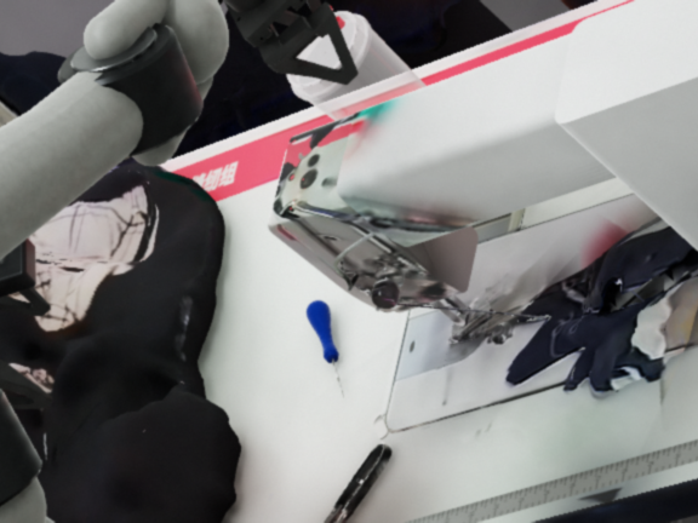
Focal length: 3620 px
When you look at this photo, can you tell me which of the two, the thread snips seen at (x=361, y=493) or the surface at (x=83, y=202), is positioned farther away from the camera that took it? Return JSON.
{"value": "surface at (x=83, y=202)"}
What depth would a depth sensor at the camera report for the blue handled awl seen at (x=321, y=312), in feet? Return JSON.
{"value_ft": 10.2}
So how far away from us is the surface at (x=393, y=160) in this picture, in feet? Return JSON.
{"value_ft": 9.1}
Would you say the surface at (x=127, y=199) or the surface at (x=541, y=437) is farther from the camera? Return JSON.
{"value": "surface at (x=127, y=199)"}
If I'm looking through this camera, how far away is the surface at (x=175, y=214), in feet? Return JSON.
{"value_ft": 10.9}
